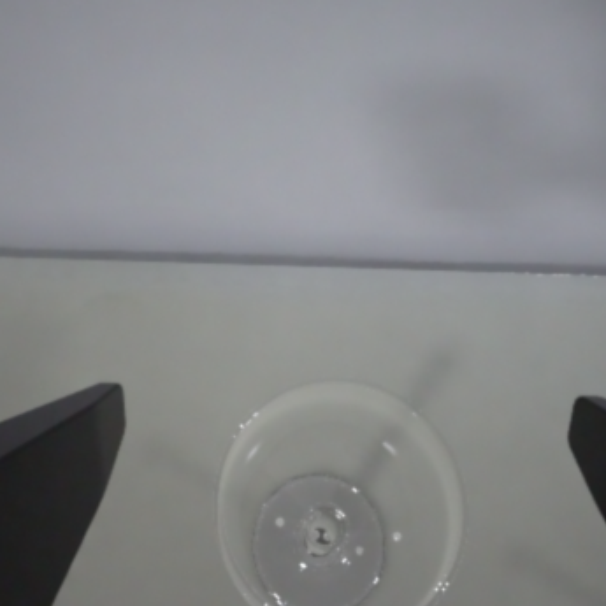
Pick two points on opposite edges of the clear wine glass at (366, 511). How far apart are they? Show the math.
True span ≈ 5.1 cm
Edges: (212, 511), (468, 511)
Apparent span = 468 − 212 = 256 px
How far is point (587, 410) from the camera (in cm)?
10.3
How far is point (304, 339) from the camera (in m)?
0.279
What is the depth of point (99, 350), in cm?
27.9
